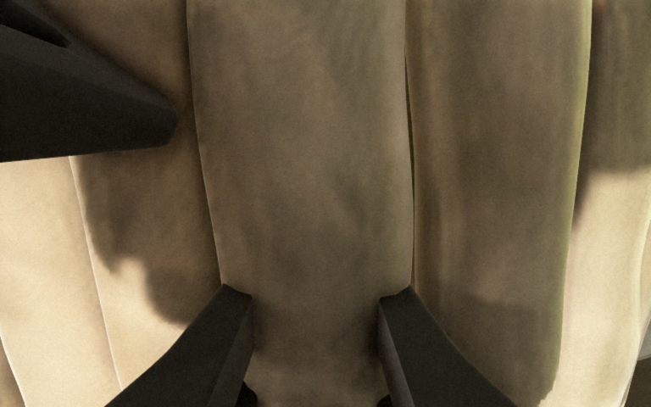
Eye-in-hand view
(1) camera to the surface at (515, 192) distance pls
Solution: 7.3 cm from the camera.
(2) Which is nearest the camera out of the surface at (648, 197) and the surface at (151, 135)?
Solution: The surface at (151, 135) is closest.
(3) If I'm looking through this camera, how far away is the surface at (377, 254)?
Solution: It's roughly 7.2 cm from the lens.
